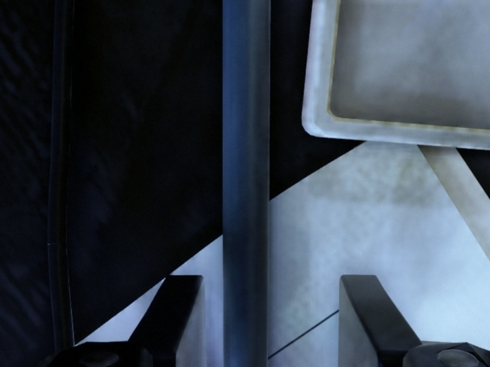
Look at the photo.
Operator: The distance from the gripper fingertips to the spot at pixel (60,156) is what?
Robot: 5 centimeters
Operator: Camera frame question: should the TCP go up or down to point at the spot at pixel (348,209)?
Robot: up
Operator: What's the forward offset of the spot at pixel (348,209) from the fingertips along the tool axis?
Robot: 1 centimeter
